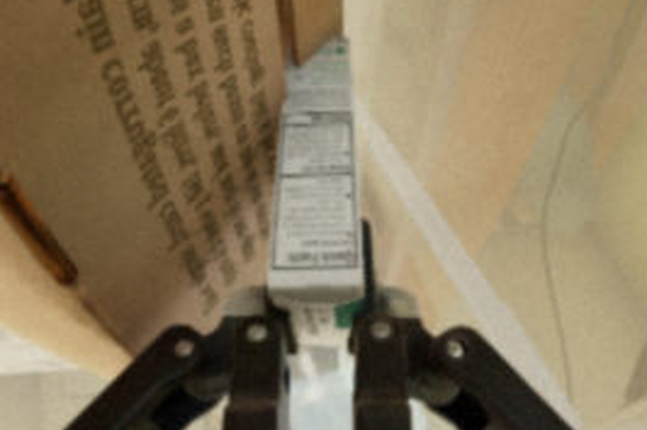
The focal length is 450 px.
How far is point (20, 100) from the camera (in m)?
0.06
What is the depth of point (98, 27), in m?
0.07
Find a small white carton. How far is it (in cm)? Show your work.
Location: (312, 144)
Endpoints: (275, 191), (359, 191)
Span in the image = 359 − 275 = 84 px
True span ≈ 2.3 cm
Depth = focal length × true span ÷ span in the image = 450 × 2.3 ÷ 84 = 12.3 cm
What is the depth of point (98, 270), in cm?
9.4
